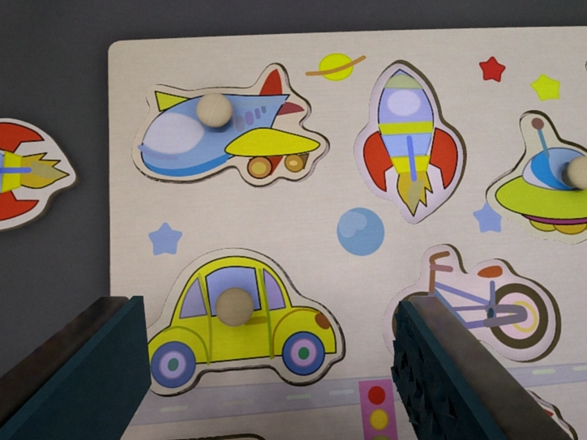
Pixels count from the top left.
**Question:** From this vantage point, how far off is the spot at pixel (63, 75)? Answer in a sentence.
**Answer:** In camera coordinates, the spot at pixel (63, 75) has a depth of 15.7 centimeters.

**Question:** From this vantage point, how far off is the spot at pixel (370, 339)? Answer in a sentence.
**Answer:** In camera coordinates, the spot at pixel (370, 339) has a depth of 14.0 centimeters.

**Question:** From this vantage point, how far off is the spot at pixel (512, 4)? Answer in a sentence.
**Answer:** In camera coordinates, the spot at pixel (512, 4) has a depth of 17.7 centimeters.

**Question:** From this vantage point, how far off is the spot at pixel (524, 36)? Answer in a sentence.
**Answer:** In camera coordinates, the spot at pixel (524, 36) has a depth of 16.4 centimeters.

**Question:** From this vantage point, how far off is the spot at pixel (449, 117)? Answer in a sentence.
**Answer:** In camera coordinates, the spot at pixel (449, 117) has a depth of 15.6 centimeters.

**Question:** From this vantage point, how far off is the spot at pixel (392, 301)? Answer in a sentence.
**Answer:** In camera coordinates, the spot at pixel (392, 301) has a depth of 14.6 centimeters.

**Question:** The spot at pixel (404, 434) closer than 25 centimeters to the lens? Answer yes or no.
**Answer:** Yes

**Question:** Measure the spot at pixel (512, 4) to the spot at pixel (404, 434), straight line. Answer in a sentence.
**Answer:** Taking depth into account, the spot at pixel (512, 4) and the spot at pixel (404, 434) are 19.7 centimeters apart.

